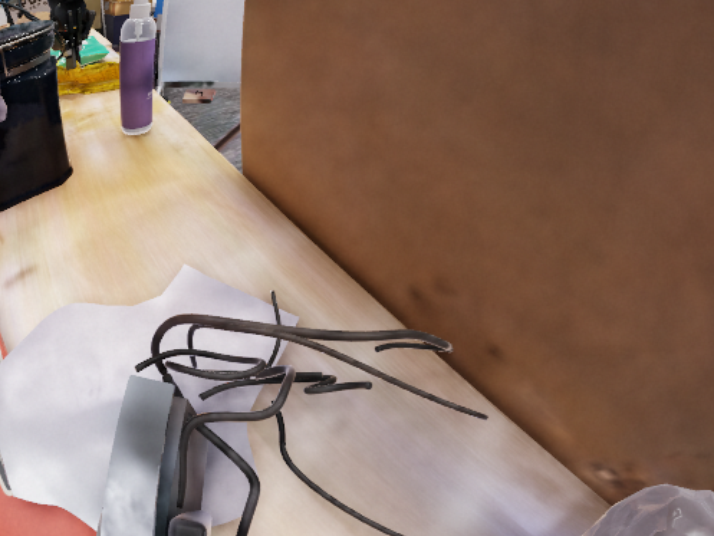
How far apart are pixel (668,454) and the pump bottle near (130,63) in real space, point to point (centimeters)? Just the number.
63.7
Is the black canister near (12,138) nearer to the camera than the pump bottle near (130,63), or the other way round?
black canister
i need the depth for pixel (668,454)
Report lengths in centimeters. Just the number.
14.0
